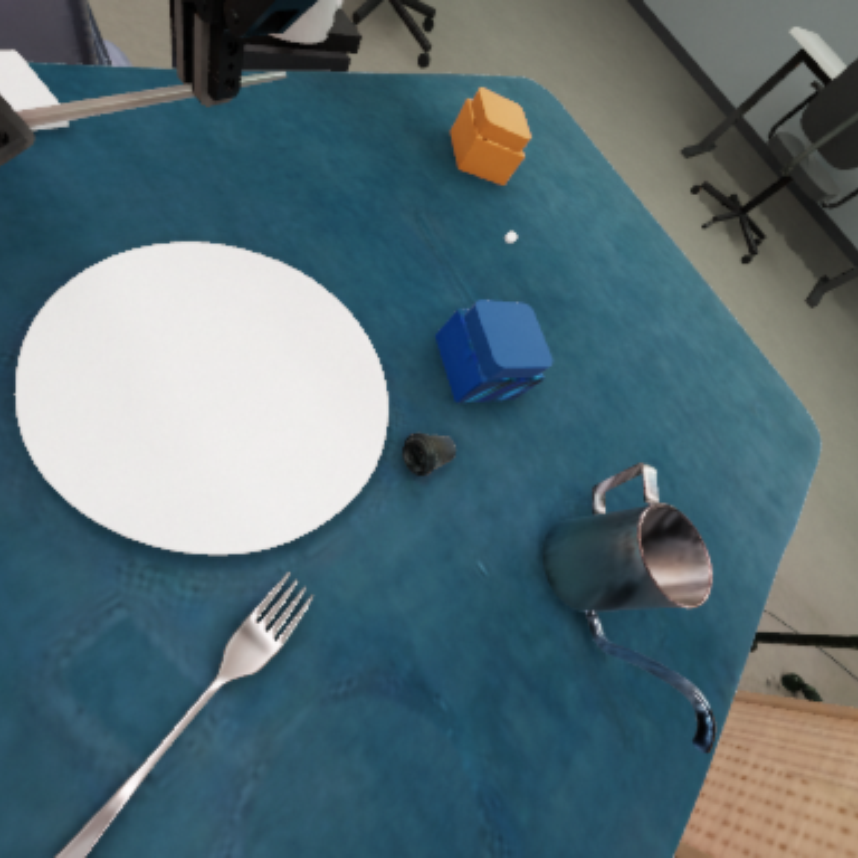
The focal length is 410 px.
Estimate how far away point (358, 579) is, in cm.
25.8
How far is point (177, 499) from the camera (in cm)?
22.8
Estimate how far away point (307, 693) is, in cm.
22.5
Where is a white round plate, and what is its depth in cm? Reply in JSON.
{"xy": [188, 380], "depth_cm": 26.0}
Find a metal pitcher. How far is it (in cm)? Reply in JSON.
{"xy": [582, 555], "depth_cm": 28.5}
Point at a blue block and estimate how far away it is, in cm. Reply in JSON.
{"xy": [490, 360], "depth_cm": 30.4}
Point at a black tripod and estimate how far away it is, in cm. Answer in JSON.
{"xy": [814, 640], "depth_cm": 80.1}
